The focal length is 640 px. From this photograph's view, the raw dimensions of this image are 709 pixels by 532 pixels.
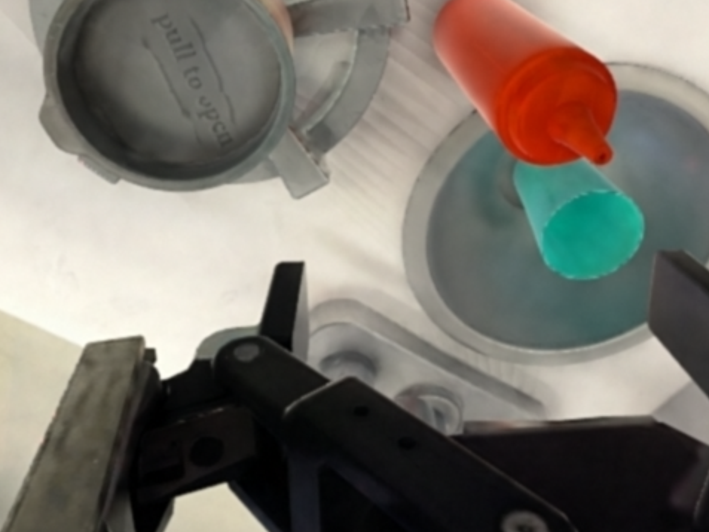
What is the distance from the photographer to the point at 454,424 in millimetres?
337

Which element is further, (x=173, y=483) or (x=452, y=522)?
(x=173, y=483)

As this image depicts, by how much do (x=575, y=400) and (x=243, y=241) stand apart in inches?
8.09

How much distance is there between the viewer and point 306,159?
245mm

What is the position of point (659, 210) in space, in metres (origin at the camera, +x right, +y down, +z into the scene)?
(0.163, -0.031, 0.335)

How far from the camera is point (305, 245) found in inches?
11.77

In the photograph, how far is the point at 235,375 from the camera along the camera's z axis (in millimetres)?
110

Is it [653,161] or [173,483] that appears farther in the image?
[653,161]

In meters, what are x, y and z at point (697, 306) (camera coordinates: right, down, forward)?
(0.075, 0.008, 0.139)

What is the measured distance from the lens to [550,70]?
162 mm

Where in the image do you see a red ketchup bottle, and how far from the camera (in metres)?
(489, 24), 0.196 metres

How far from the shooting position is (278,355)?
0.372 feet

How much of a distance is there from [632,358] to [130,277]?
0.856 ft

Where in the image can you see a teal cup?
(575,192)

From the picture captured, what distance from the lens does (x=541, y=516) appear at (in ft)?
0.247

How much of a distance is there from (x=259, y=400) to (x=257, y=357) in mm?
11

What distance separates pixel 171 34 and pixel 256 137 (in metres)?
0.038

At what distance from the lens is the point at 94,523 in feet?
0.256
